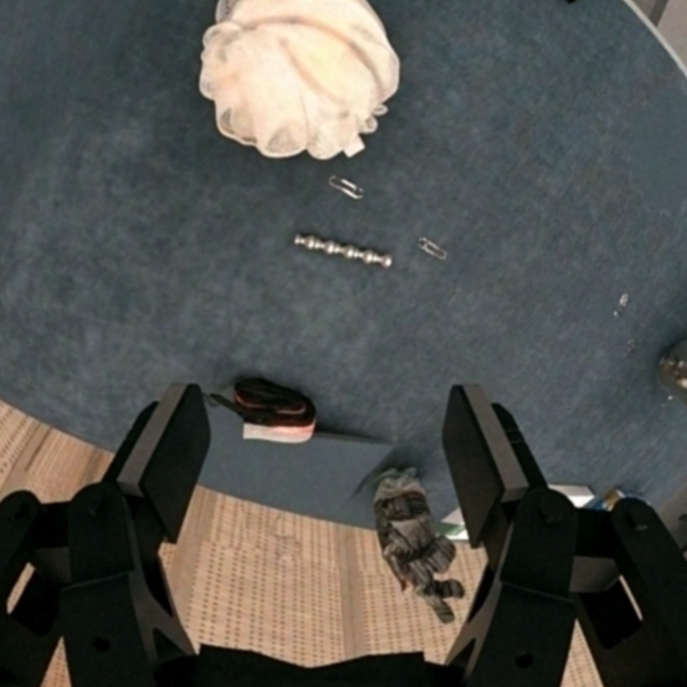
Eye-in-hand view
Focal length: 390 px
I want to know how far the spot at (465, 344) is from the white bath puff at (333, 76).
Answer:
275 mm
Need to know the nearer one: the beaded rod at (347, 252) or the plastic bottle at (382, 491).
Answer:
the beaded rod
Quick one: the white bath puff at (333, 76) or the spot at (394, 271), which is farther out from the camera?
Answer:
the spot at (394, 271)
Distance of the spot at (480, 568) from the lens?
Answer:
1045 mm
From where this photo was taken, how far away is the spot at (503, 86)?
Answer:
244 mm
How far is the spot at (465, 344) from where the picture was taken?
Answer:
373 mm
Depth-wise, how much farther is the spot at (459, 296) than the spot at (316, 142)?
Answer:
139 mm
